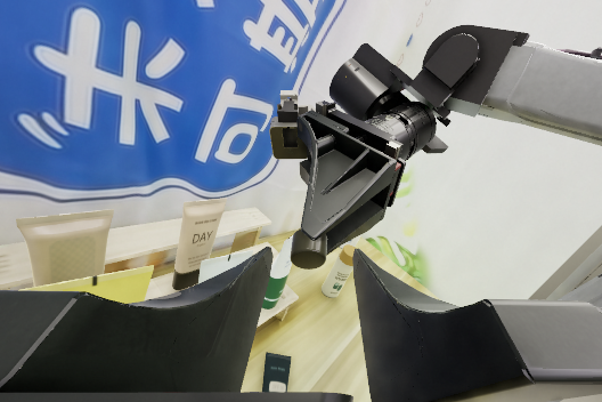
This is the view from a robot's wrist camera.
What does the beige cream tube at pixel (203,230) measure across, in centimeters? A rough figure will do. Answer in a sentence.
The real-world width of the beige cream tube at pixel (203,230) is close to 4 centimeters.
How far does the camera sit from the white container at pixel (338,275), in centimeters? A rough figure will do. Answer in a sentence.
Measured from the camera, the white container at pixel (338,275) is 45 centimeters away.
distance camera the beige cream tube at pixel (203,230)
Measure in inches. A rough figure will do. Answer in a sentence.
Measured from the camera, the beige cream tube at pixel (203,230) is 10 inches away.
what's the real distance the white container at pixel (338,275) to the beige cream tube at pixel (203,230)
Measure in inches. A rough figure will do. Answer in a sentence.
The Euclidean distance from the white container at pixel (338,275) to the beige cream tube at pixel (203,230) measures 11 inches.
